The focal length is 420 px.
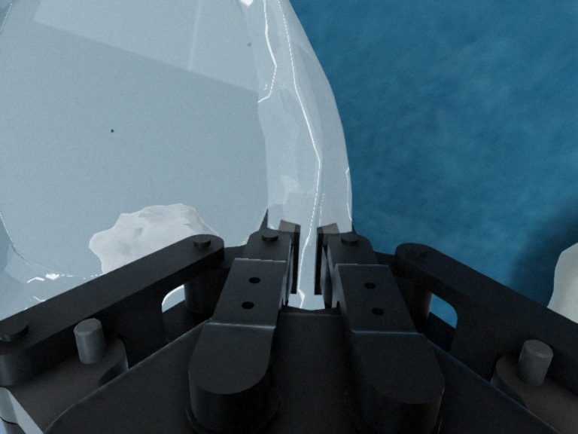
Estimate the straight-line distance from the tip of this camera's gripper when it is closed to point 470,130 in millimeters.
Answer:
127

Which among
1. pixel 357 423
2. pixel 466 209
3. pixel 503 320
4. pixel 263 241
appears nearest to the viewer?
pixel 357 423

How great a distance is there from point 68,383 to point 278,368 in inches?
1.56

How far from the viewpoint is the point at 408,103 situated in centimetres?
23.3

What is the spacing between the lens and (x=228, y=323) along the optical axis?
0.248 feet

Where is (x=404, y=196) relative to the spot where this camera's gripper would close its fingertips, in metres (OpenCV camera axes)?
(0.063, -0.015, 0.093)

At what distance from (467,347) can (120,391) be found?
7.6 centimetres

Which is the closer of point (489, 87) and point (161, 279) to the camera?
point (161, 279)

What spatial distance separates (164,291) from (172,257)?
1.1 cm

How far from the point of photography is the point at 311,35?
0.236m

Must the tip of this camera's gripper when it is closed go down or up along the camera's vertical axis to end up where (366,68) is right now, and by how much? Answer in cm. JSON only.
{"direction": "up", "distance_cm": 8.6}

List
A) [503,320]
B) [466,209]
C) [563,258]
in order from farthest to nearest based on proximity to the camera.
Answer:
[466,209] > [563,258] > [503,320]

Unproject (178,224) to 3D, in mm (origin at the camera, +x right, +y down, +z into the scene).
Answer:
(-70, 5, 263)

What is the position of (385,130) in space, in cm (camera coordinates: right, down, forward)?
(5.6, -5.0, 24.1)

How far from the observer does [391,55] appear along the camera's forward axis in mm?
228

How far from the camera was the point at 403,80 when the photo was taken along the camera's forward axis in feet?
0.755

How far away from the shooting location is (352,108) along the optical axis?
0.243 meters

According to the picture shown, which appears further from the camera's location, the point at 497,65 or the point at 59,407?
the point at 497,65

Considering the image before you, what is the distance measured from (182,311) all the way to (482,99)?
7.51 inches

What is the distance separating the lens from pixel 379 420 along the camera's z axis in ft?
0.199

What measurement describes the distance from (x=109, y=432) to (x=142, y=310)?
0.036m

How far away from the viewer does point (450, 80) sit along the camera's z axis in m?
0.223

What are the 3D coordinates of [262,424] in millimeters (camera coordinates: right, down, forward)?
(-4, 31, 62)

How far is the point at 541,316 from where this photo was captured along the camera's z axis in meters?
0.089

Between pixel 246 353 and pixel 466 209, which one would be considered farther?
pixel 466 209

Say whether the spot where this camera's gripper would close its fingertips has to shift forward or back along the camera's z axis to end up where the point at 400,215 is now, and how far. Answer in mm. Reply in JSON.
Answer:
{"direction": "forward", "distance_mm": 98}
